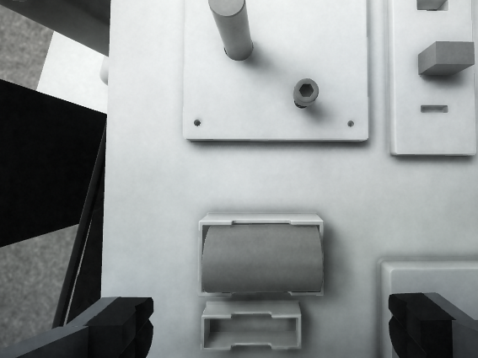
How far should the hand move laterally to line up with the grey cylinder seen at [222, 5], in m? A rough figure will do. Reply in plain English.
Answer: With respect to the gripper tips, the lateral displacement of the grey cylinder seen at [222, 5] is 0.02m to the left.
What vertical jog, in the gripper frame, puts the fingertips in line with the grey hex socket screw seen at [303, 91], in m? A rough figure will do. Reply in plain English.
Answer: The up/down offset of the grey hex socket screw seen at [303, 91] from the tool axis, in gripper coordinates, is 0.09m up.
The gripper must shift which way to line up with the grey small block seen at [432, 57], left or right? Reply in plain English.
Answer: The grey small block seen at [432, 57] lies to the gripper's right.
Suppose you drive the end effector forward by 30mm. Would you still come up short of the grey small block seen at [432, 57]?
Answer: Yes
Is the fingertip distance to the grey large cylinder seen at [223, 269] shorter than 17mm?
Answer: No
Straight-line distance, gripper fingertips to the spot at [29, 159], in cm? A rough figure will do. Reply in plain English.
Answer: The distance separating the spot at [29, 159] from the fingertips is 27cm.
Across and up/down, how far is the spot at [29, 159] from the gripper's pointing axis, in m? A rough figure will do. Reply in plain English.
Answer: Aligning the claw with the spot at [29, 159] in the gripper frame takes 0.22m to the left and 0.06m up.
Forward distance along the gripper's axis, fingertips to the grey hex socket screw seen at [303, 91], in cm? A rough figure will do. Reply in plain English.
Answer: The along-axis distance from the fingertips to the grey hex socket screw seen at [303, 91] works out to 4cm.
